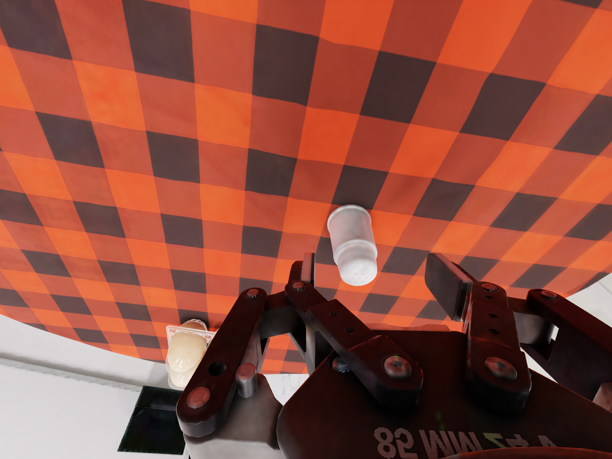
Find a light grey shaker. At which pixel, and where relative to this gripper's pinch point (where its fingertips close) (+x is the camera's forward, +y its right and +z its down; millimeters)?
[354,222], offset (56, 1, -26)

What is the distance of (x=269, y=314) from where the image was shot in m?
0.108

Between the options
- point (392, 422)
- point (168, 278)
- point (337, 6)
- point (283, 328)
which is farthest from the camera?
point (168, 278)

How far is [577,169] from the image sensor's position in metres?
0.217

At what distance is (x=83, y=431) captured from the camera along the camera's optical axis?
82.0 cm

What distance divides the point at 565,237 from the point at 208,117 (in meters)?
0.359

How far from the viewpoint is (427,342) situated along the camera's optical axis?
0.274ft

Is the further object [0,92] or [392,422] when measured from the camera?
[0,92]

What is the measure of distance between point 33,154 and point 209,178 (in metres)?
0.146

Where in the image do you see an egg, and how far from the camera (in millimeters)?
(183, 344), 323 millimeters

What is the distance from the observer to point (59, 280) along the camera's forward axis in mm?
318

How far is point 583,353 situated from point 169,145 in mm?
262

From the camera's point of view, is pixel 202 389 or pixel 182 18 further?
pixel 182 18

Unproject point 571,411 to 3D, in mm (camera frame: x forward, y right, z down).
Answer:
(62, 64, 44)

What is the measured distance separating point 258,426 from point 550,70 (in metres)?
0.261

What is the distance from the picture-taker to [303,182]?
22.9 centimetres

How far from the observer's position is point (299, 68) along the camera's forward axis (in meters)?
0.175

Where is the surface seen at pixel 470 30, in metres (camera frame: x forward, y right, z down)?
(0.161, 0.103, -0.125)

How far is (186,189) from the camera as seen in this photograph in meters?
0.235
